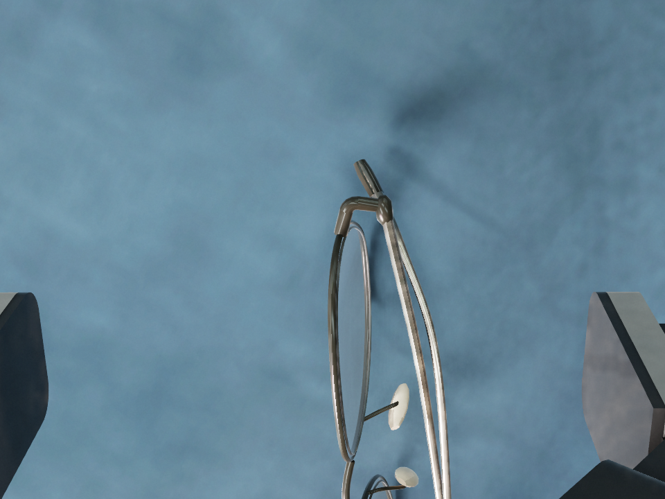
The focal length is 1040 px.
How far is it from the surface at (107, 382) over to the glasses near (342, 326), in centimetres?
around 6.9 centimetres
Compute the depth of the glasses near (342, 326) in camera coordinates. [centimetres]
around 23.9 centimetres
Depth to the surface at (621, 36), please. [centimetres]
around 23.1 centimetres
